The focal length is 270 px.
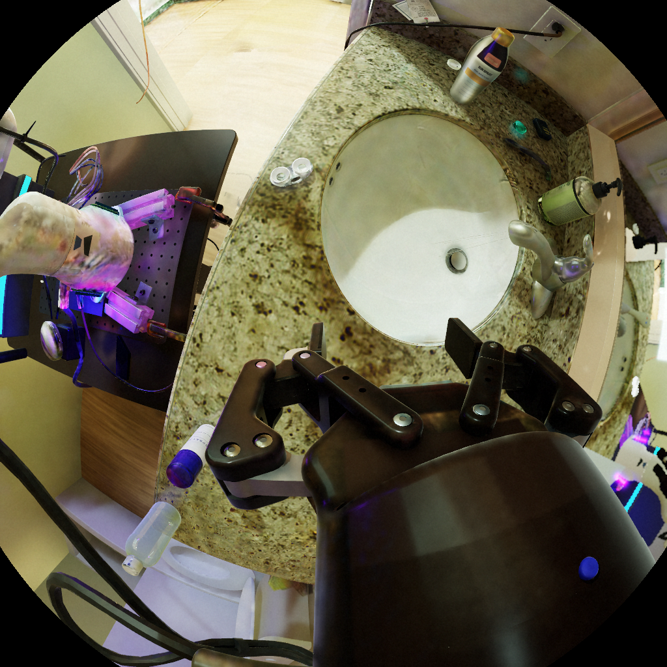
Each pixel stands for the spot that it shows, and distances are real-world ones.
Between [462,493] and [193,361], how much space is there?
1.263 feet

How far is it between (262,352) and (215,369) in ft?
0.240

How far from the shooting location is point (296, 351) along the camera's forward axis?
0.132 m

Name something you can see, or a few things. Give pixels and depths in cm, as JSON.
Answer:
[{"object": "soap dispenser", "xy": [576, 192], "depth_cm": 27.0}, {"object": "clear plastic bottle", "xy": [148, 547], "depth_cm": 24.7}, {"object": "silver faucet", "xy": [528, 235], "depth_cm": 29.6}]

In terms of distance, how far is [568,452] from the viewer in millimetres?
33

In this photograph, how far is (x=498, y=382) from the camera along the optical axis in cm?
8.3

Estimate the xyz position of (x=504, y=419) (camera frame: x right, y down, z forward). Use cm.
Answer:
(5.7, 2.8, 7.5)

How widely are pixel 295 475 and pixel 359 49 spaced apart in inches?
26.00

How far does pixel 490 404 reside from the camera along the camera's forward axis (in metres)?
0.074

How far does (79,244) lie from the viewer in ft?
0.837

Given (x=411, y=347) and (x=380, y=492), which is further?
(x=411, y=347)

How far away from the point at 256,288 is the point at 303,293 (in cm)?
6.3

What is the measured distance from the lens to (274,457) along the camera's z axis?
0.070 meters

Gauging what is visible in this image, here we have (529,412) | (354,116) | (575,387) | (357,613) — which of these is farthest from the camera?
(354,116)

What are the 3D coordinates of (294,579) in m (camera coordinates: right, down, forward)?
(-0.080, 0.496, 0.388)

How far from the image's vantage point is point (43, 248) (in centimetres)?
19.1

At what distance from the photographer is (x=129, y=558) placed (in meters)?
0.214

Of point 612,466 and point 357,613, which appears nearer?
point 357,613
